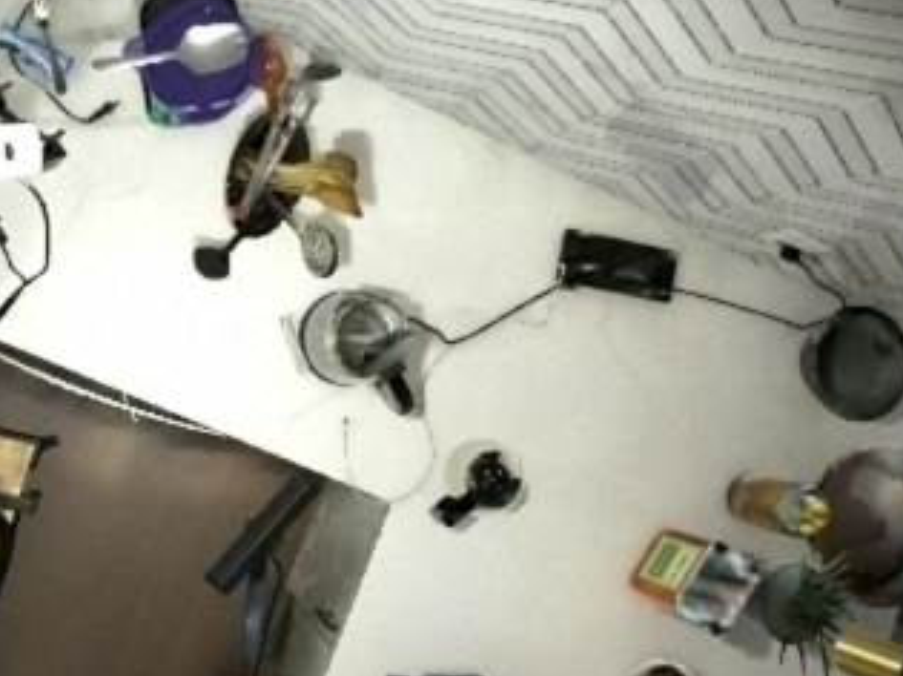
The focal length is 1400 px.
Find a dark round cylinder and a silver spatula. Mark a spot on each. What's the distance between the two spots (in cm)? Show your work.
Dark round cylinder: pixel (864, 359), depth ≈ 253.5 cm
Silver spatula: pixel (204, 41), depth ≈ 206.6 cm
Offset in the image plane ≈ 122.3 cm
Depth offset = 253.5 − 206.6 = 46.9 cm
Total distance = √(offset in the image plane² + depth offset²) = √(122.3² + 46.9²) = 131.0 cm
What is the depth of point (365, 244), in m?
2.357
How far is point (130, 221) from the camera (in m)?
2.261
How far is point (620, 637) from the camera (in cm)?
239.2
